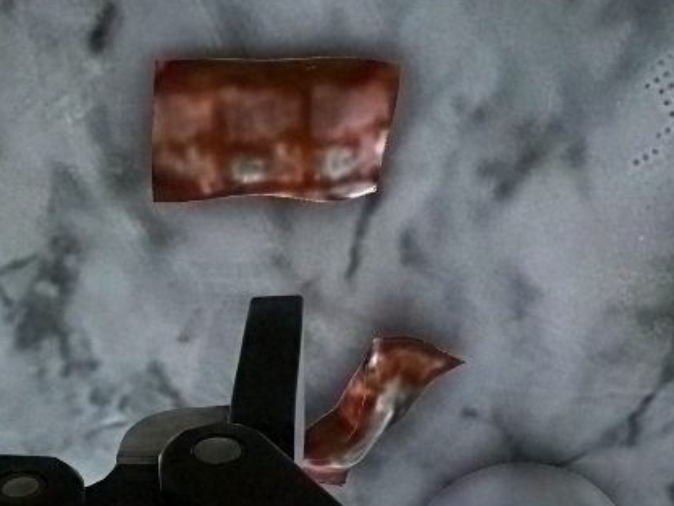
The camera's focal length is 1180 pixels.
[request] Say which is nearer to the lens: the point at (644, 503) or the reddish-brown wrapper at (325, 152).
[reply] the reddish-brown wrapper at (325, 152)
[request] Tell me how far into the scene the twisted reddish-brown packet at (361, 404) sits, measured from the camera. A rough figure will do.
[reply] about 31 centimeters
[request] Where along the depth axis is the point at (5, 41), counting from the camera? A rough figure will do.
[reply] about 30 centimeters
